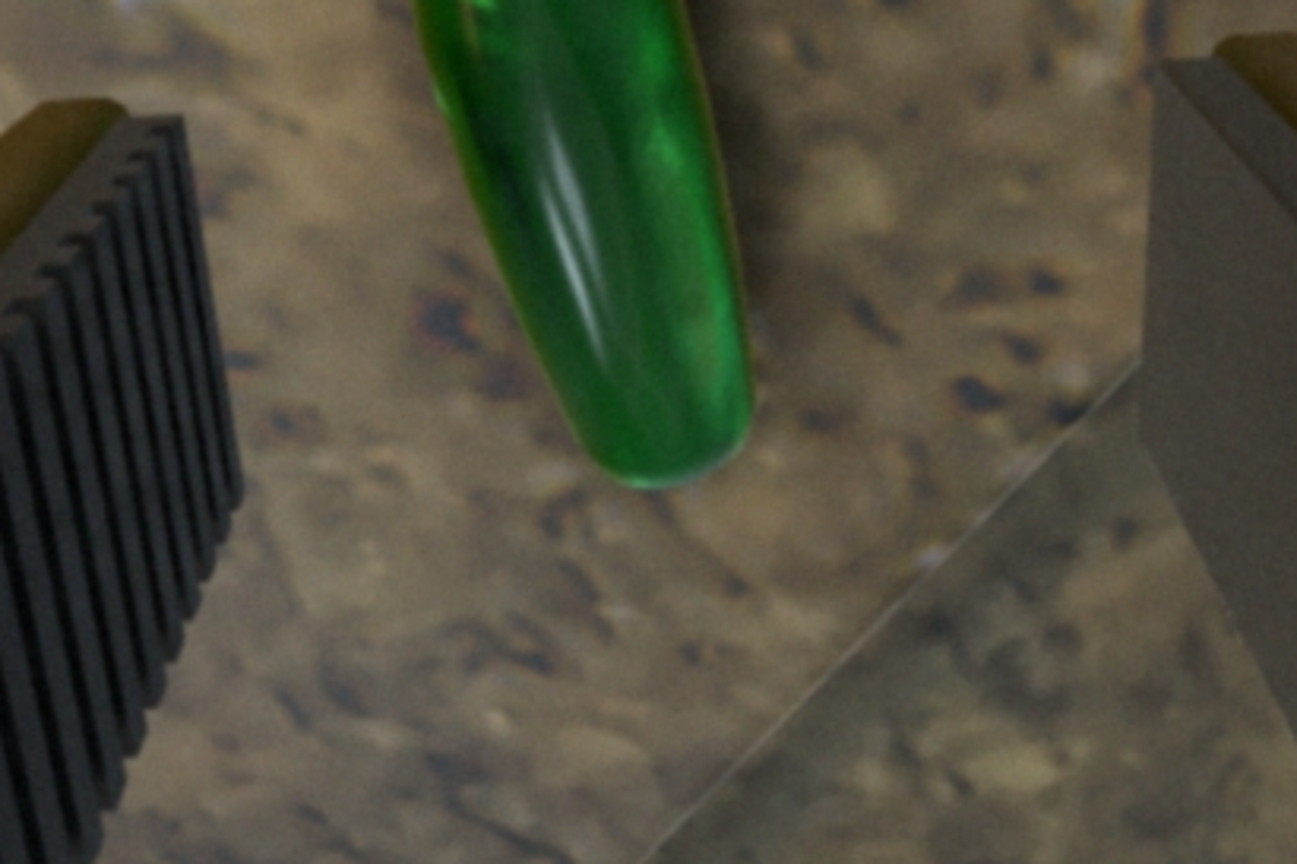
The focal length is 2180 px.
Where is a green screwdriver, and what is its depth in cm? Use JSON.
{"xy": [567, 96], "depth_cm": 18.2}
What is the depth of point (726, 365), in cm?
20.6
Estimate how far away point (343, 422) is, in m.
0.231
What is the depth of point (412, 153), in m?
0.210
